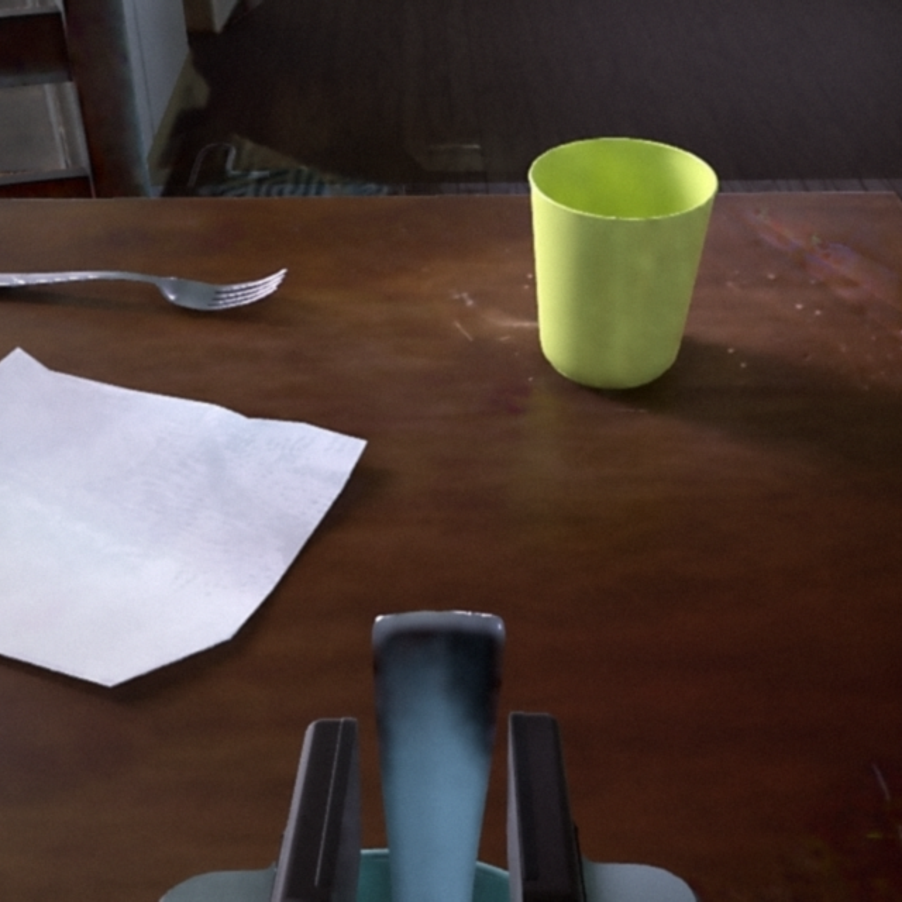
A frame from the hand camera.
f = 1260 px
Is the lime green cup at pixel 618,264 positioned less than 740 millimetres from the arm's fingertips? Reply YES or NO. YES
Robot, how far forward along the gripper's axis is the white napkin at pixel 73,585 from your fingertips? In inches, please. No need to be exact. 10
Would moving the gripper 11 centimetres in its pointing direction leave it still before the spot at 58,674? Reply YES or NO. YES
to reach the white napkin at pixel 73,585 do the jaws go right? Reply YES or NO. NO
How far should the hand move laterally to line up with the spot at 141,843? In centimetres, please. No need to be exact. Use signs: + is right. -9
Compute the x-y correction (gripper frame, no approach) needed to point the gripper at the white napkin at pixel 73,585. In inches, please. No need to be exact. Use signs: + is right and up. -5, -4
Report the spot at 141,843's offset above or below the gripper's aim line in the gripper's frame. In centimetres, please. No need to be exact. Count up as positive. -13
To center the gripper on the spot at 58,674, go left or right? left
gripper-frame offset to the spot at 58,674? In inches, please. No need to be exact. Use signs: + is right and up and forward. -5, -4, 8
